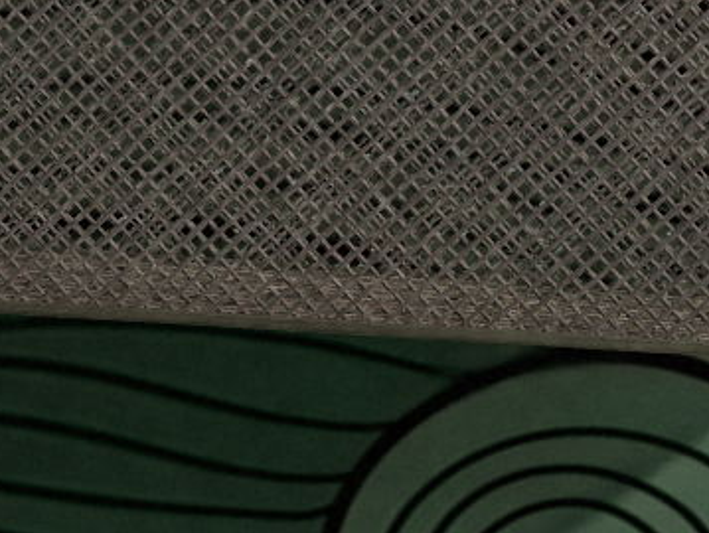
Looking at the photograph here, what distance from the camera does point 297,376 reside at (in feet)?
1.60

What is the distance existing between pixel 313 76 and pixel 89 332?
144 mm

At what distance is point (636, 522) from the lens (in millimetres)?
491

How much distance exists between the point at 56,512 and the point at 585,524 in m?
0.13

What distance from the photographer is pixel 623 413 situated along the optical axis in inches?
19.09

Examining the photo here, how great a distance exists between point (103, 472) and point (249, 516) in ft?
0.12

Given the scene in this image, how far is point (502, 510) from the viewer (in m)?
0.49

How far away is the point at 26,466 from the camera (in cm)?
49.5

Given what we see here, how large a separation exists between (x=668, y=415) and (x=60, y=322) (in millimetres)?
146

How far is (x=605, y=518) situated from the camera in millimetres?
491

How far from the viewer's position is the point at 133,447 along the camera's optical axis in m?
0.49

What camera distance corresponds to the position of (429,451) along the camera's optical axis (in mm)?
489

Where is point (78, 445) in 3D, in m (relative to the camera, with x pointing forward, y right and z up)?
(0.493, -0.067, -0.043)

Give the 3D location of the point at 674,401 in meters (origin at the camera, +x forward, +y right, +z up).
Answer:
(0.484, 0.075, -0.032)

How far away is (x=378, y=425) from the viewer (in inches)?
19.22

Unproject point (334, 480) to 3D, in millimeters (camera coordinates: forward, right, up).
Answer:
(492, -5, -51)
